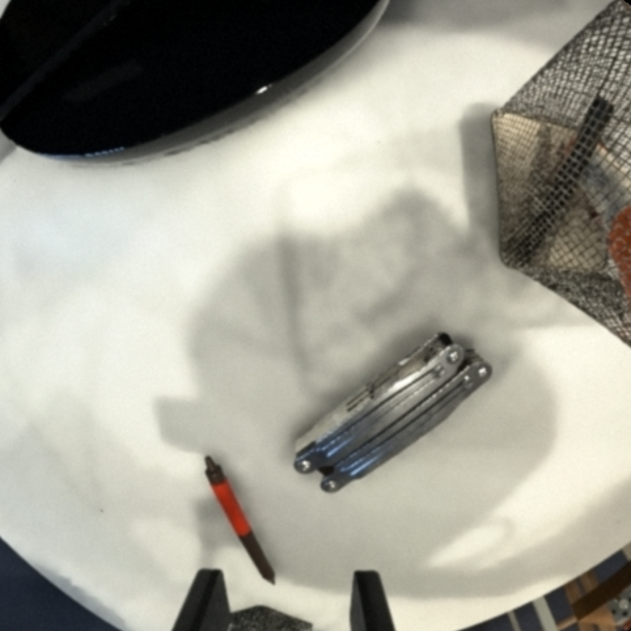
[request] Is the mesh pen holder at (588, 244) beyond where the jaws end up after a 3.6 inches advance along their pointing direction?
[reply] No
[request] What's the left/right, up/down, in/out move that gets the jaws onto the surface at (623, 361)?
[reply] 7.9 inches to the right, then 2.3 inches up, then 2.8 inches forward
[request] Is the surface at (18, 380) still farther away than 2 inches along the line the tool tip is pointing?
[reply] Yes
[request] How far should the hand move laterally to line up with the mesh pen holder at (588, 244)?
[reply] 5.6 inches to the right
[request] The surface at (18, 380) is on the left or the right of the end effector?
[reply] Left
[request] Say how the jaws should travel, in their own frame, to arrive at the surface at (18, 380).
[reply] 6.9 inches to the left, then 1.7 inches up, then 3.3 inches forward
